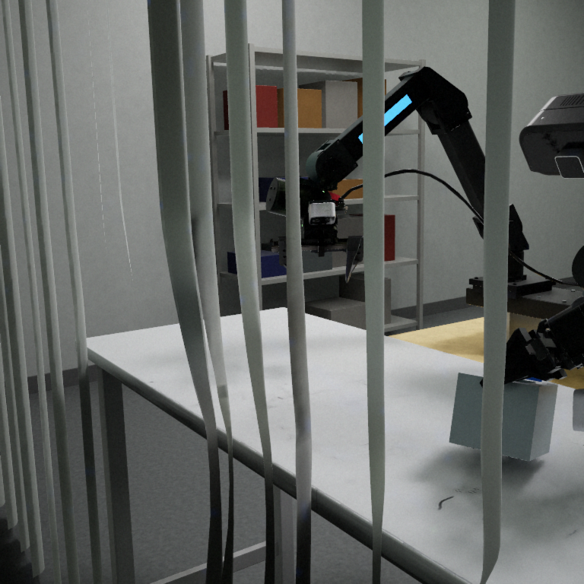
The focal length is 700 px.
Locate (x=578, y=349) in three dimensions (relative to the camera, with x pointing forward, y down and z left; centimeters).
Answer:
(72.2, 5.9, -29.4)

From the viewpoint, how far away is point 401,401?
41.11 inches

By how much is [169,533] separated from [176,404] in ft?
4.135

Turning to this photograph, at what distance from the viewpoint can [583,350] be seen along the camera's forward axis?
0.722 meters

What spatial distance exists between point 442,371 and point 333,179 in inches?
14.95

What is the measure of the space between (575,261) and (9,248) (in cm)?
145.3

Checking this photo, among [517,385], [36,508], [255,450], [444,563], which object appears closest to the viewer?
[444,563]

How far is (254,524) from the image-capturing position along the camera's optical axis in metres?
2.206

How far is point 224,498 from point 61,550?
21.62 inches

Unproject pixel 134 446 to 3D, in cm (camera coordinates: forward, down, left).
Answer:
(283.9, 62.5, 63.4)

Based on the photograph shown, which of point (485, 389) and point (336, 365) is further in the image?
point (336, 365)

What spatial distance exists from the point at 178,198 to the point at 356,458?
401 mm

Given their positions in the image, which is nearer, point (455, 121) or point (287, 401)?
point (287, 401)

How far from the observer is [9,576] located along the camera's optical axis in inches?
76.95

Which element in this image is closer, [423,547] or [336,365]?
[423,547]

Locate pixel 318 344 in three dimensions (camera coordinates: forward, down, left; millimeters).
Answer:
(1384, 103, -52)

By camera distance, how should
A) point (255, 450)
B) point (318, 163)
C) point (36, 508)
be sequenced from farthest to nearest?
point (36, 508) → point (318, 163) → point (255, 450)

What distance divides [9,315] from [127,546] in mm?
654

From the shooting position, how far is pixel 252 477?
2.539m

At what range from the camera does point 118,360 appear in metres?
1.296

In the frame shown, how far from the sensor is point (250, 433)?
933 mm

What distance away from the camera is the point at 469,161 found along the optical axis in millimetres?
1310

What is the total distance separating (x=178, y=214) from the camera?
3.033ft
